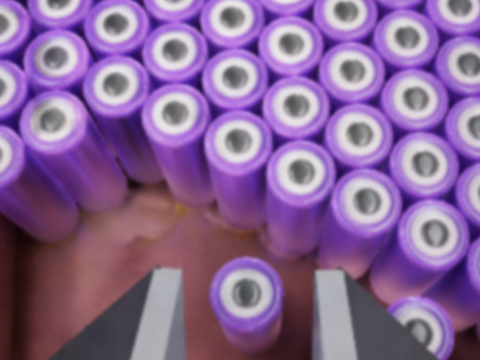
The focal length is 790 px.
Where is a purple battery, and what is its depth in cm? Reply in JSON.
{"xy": [253, 308], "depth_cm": 19.2}
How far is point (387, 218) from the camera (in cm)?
20.0
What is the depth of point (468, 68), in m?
0.215
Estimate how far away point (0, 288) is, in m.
0.245
